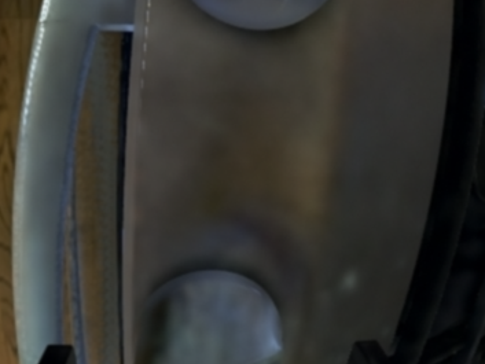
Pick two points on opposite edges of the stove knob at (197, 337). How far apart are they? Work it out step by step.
Physical size ≈ 4.4 cm
Edges: (134, 337), (281, 337)
Apparent size = 281 − 134 = 147 px
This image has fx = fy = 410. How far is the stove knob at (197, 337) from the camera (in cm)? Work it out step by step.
Depth = focal length × physical size / apparent size = 410 × 4.4 / 147 = 12.3 cm
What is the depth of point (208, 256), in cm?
12.6
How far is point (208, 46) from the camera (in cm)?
10.5
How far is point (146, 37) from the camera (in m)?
0.10
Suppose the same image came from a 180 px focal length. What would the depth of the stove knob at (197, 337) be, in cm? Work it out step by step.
Depth = focal length × physical size / apparent size = 180 × 4.4 / 147 = 5.4 cm
